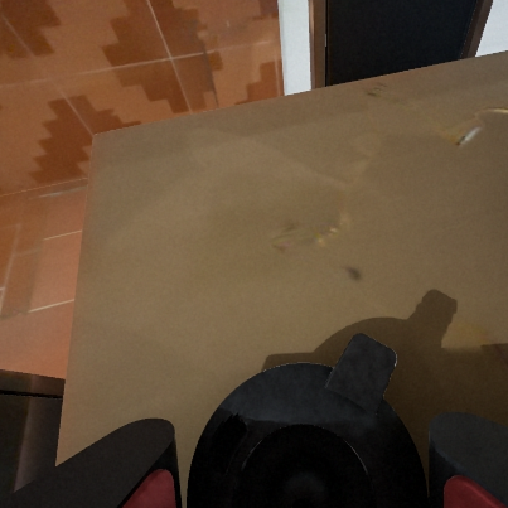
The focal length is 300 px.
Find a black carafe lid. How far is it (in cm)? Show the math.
Position in the image: (310, 464)
Edge pixels: (189, 471), (423, 471)
Span in pixels = 423 - 189 = 234 px
Physical span ~ 8.5 cm
Depth = focal length * physical span / span in pixels = 300 * 8.5 / 234 = 10.9 cm
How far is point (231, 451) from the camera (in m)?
0.11
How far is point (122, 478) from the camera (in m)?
0.09
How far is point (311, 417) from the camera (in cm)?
10.8
